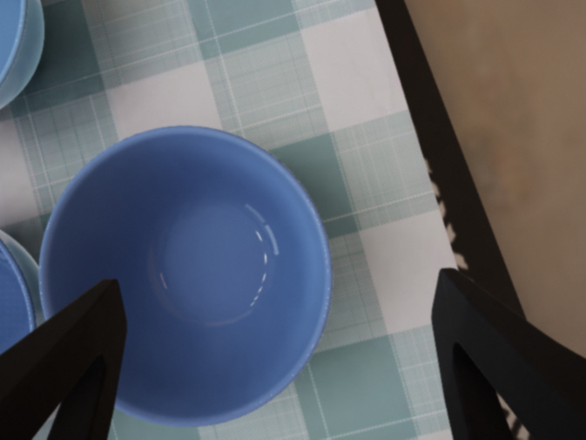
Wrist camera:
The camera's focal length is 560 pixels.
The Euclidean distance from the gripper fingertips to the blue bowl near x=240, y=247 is 28.3 cm.
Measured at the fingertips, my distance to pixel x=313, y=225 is 19.8 cm.
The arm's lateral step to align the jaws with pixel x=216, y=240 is 5.0 cm left.
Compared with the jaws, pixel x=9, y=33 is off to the left.
